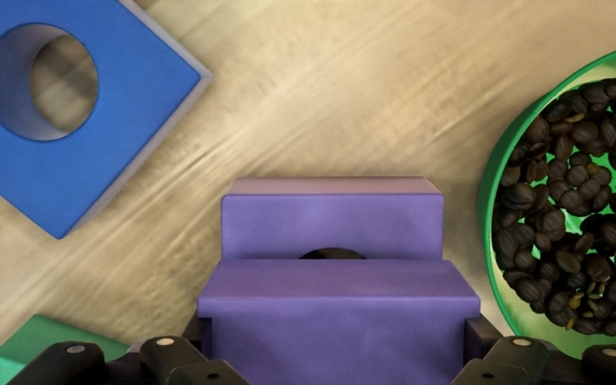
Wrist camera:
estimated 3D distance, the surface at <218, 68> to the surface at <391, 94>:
6.8 centimeters.
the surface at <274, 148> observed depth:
25.4 centimeters.
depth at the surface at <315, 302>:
17.3 centimeters.
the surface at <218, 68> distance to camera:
24.9 centimeters.
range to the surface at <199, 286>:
26.3 centimeters.
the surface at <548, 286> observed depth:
24.2 centimeters.
